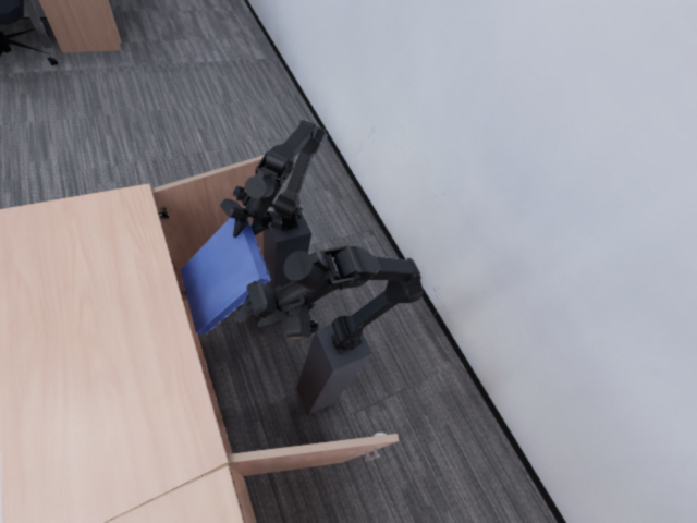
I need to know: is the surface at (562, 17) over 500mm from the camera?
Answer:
Yes.
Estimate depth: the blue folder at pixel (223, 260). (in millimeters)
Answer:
1067
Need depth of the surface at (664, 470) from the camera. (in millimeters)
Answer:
1198
